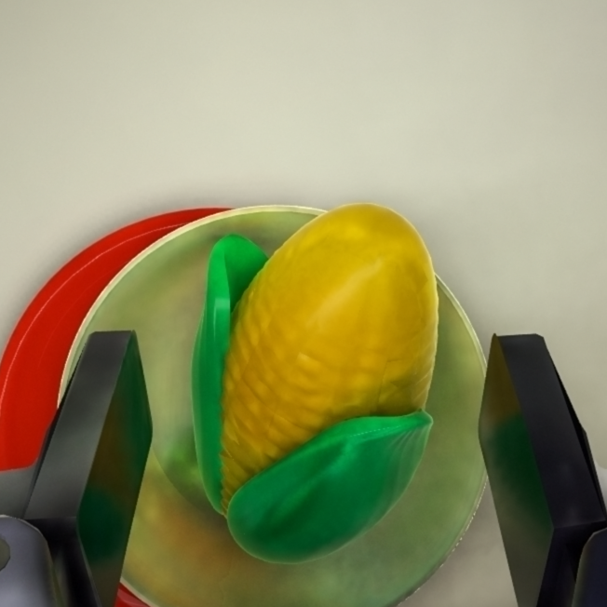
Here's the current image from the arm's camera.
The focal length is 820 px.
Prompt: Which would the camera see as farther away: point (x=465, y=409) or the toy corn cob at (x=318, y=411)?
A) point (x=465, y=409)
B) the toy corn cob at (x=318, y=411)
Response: A

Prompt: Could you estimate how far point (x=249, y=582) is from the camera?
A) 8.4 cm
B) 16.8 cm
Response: B

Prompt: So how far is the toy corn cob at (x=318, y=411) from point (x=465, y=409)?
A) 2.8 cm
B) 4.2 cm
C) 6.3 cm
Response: B

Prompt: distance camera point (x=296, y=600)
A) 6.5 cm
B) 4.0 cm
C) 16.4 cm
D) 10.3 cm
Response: C

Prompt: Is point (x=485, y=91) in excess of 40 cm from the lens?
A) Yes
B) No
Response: B

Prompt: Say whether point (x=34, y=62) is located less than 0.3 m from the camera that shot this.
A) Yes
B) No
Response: A

